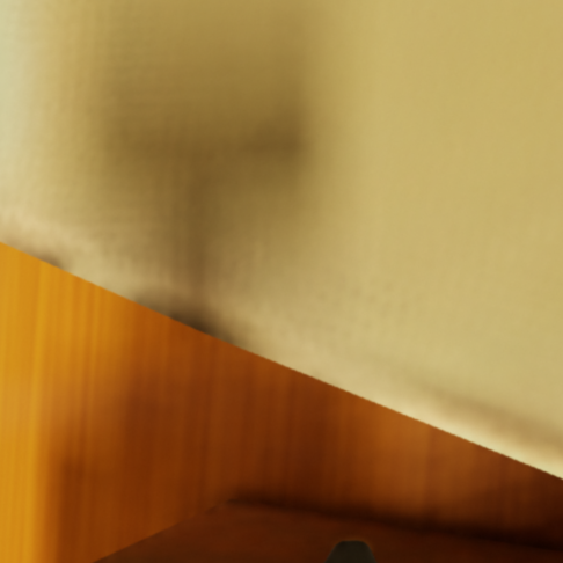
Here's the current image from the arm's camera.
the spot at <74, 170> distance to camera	14.7 cm.
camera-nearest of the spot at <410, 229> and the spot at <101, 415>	The spot at <410, 229>.
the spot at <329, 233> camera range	12.5 cm.
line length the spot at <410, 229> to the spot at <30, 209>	7.5 cm.
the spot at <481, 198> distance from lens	11.5 cm.
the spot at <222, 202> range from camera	13.3 cm.
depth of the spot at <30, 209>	15.0 cm.
